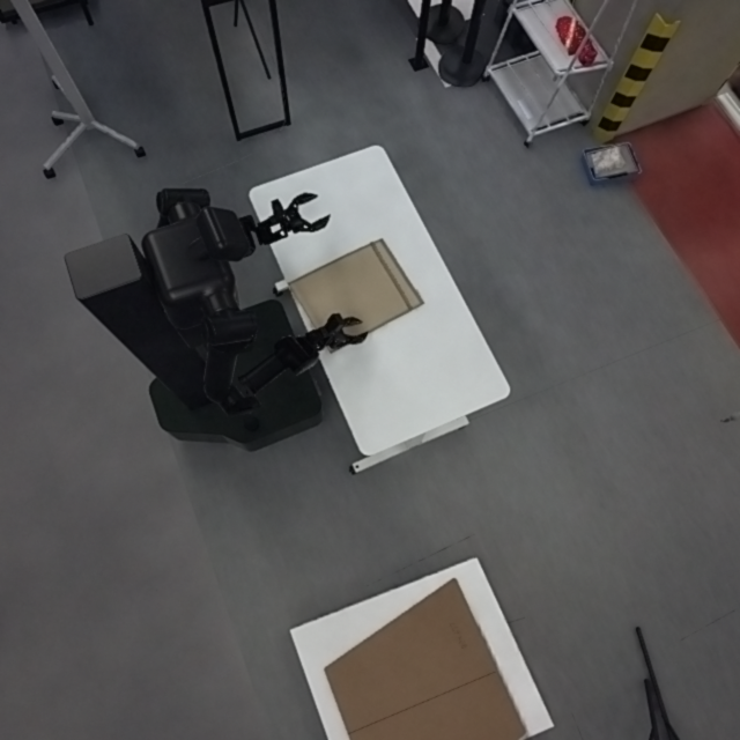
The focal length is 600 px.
Based on this photo, what's the distance between the blue bin at <596, 174> and the white box at <352, 621>?
1: 4.8 feet
2: 8.9 feet
Answer:
2
What's the 3D distance the rack at <552, 56> to the surface at <429, 354>?
1: 6.5 feet
2: 13.2 feet
Answer:
1
Is the blue bin at <596, 174> more than 30 feet from where the picture was taken?
1: Yes
2: No
Answer:
2
Work out how far the white box at <352, 621> is from the camera's viewpoint.
1: 8.5 feet
2: 15.1 feet
Answer:
1
Compute the depth of the surface at <276, 398> in camera coordinates.
1: 12.4 feet
2: 17.7 feet
3: 8.7 feet
Answer:
3
Measure how far the surface at <601, 445> and the surface at <126, 692> are from each other.
1: 16.8 feet
2: 8.0 feet
Answer:
2
What's the length of the vector from the surface at <276, 398> to the surface at <464, 554>?
1: 1.4 feet
2: 2.3 feet
3: 6.0 feet
4: 3.7 feet
Answer:
4
